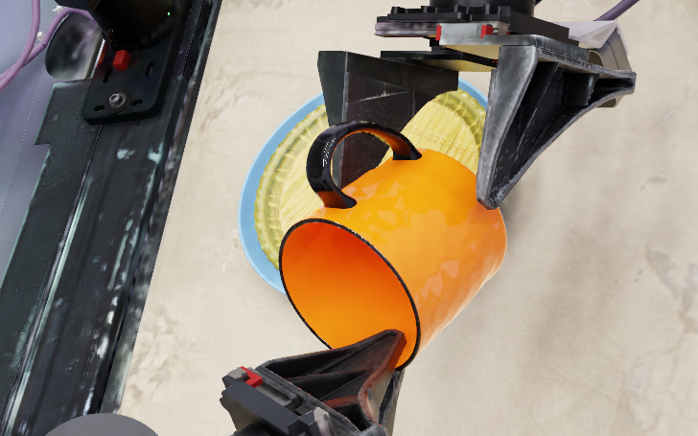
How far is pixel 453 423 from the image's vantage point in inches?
30.05

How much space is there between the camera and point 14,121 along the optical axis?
108.2cm

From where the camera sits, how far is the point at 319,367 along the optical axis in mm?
631

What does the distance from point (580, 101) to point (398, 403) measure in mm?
243

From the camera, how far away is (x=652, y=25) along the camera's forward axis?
34.58 inches

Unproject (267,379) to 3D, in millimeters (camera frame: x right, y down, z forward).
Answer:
(-38, 76, 592)

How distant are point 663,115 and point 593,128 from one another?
0.156 ft

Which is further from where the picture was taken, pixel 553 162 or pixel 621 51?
pixel 553 162

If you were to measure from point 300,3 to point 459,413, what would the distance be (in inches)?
16.35

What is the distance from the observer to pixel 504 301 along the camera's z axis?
2.617 ft

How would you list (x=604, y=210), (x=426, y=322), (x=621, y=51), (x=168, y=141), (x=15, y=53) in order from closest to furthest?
1. (x=426, y=322)
2. (x=621, y=51)
3. (x=604, y=210)
4. (x=168, y=141)
5. (x=15, y=53)

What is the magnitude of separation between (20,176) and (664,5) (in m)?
0.529

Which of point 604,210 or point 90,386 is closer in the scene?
point 604,210

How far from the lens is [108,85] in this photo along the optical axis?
1046mm

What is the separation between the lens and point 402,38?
0.967m

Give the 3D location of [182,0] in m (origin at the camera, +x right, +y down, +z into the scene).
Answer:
(-0.141, -0.185, 1.074)

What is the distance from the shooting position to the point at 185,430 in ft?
2.749

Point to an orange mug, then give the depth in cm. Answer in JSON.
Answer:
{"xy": [396, 266], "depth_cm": 58.4}
